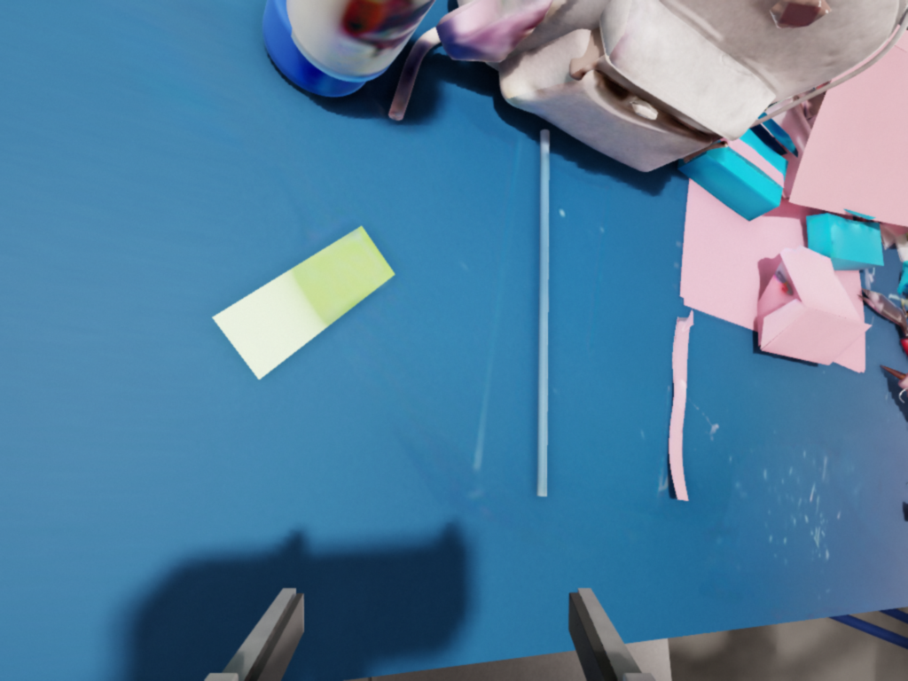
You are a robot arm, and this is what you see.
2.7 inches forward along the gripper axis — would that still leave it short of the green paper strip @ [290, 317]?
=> Yes
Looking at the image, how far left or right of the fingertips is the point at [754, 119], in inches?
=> Right 8.1 inches
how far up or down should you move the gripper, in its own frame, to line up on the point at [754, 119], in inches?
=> Up 8.6 inches
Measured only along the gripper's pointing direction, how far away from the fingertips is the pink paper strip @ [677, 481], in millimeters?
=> 275 millimeters
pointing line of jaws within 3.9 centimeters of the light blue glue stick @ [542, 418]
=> No
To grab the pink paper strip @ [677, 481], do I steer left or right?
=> Right
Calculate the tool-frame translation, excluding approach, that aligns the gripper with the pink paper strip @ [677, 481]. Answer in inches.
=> Right 7.4 inches, then down 1.8 inches
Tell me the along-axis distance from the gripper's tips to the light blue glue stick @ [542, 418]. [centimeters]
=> 22.4 centimeters
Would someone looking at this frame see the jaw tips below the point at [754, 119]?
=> Yes
